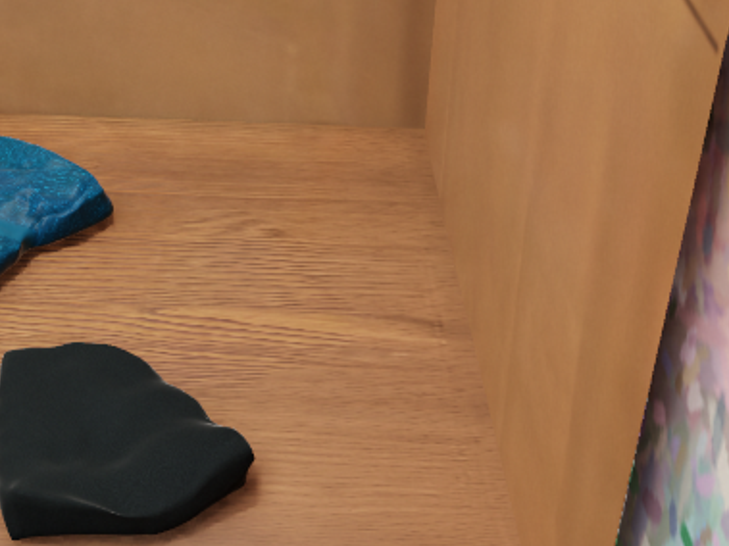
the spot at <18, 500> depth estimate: 0.84 meters
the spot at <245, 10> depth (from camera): 1.36 meters
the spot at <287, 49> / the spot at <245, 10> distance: 0.06 meters
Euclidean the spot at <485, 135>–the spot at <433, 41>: 0.35 meters
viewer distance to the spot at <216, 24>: 1.37 meters
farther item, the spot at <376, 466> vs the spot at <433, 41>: the spot at <433, 41>
